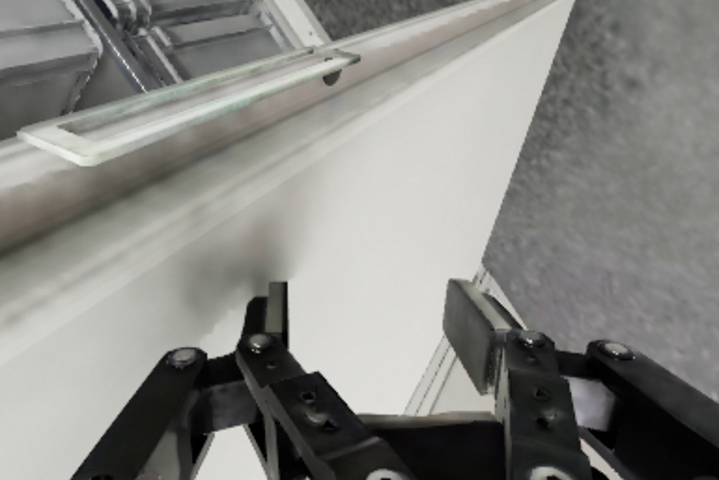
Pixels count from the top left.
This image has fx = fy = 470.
Current distance from fingertips to the surface at [307, 58]? I need it in millimetres.
91 mm
Should the TCP slide left or right to align with the surface at [296, 96]?
left
What's the left-right, up-down, front-back correction to get the jaws on the surface at [307, 176]? I need it in millimetres.
21 mm to the left / 43 mm up / 10 mm forward
Camera distance of the surface at [296, 96]? I need it in millimetres.
178 mm
